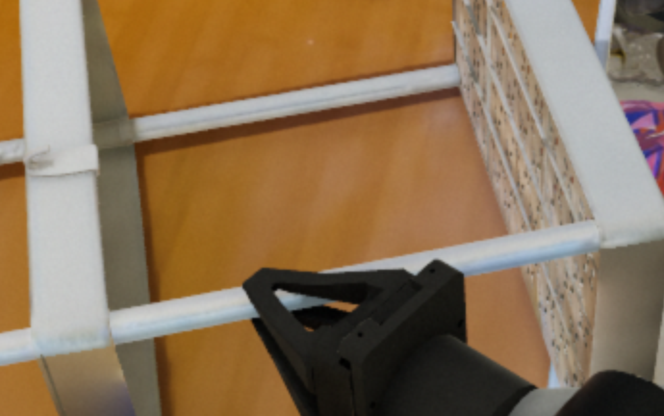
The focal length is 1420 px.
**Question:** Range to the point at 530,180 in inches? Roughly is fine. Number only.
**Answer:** 32

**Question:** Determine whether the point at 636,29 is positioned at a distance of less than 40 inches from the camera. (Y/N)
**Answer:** N.

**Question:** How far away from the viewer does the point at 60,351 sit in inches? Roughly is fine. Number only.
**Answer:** 25

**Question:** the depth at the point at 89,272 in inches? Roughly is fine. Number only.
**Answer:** 26

